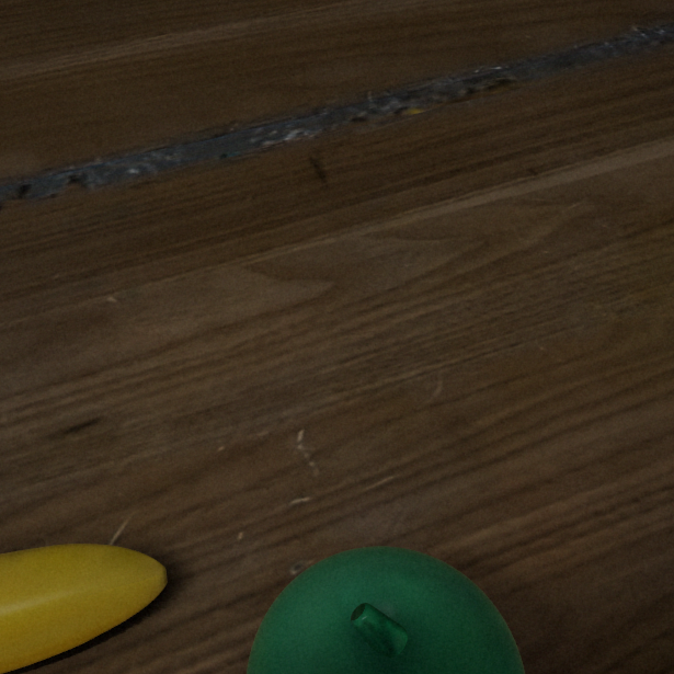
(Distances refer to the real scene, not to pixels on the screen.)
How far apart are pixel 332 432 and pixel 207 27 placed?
269 millimetres

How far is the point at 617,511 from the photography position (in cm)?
28.6

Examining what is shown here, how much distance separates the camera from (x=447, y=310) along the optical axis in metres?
0.337

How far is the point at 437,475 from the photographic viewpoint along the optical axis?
29.2 cm

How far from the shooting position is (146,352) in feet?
1.050

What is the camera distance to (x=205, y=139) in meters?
0.396

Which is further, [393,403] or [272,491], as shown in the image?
[393,403]

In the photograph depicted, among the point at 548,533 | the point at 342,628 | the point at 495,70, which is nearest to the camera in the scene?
the point at 342,628

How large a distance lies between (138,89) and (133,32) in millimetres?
52

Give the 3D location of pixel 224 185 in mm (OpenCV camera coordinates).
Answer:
(-54, -72, 377)

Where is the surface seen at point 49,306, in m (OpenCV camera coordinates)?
(-0.121, -0.013, 0.332)

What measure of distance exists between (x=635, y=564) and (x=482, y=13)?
327 mm

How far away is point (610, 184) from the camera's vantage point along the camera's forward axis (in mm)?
384

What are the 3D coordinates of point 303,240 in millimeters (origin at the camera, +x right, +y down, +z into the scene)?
(-15, -43, 358)

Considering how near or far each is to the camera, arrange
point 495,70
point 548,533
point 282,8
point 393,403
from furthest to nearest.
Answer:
point 282,8
point 495,70
point 393,403
point 548,533

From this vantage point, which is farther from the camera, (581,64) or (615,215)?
(581,64)

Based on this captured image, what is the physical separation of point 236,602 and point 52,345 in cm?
13.1

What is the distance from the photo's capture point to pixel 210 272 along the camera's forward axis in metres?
0.346

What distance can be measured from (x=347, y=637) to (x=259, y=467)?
0.371 ft

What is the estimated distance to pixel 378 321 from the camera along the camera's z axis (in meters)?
0.333

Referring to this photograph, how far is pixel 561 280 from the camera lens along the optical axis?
0.348 m

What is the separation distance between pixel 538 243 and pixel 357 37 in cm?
17.3

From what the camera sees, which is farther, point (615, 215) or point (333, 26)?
point (333, 26)
